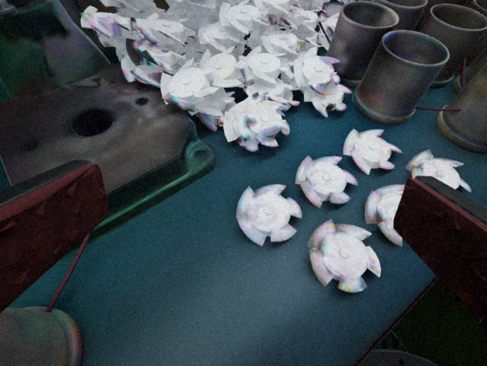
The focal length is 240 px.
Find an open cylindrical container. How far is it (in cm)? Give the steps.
Pixel: (407, 81)
Edge pixels: (391, 31), (409, 119)
Apparent size = √((409 − 391)² + (119 − 31)²) = 90 px
Real size ≈ 8.3 cm
Distance from the camera = focal length × real size ÷ apparent size = 240 × 8.3 ÷ 90 = 22.1 cm
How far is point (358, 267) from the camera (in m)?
0.156
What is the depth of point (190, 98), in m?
0.189
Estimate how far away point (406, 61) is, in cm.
19.5
